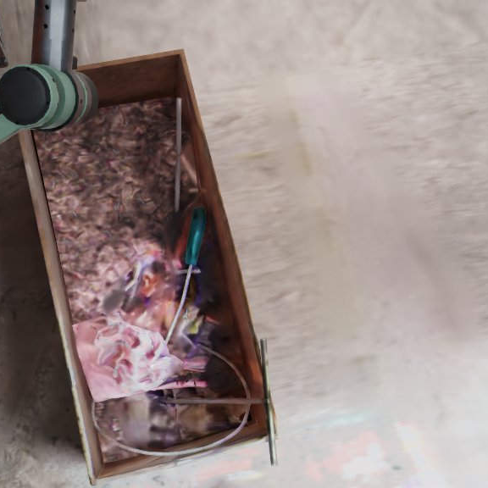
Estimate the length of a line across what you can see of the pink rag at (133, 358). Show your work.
Physical span ≈ 11.2 cm
Endpoints: (128, 324), (139, 394)
Apparent span = √((139 - 128)² + (394 - 324)²) = 71 px
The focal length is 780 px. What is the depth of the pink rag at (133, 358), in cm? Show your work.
Depth = focal length · physical span / apparent span = 780 · 11.2 / 71 = 123.0 cm
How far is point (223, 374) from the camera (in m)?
1.263
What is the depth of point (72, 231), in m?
1.282
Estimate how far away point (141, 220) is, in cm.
129.2
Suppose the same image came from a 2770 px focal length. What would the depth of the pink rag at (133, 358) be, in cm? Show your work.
Depth = focal length · physical span / apparent span = 2770 · 11.2 / 71 = 437.0 cm
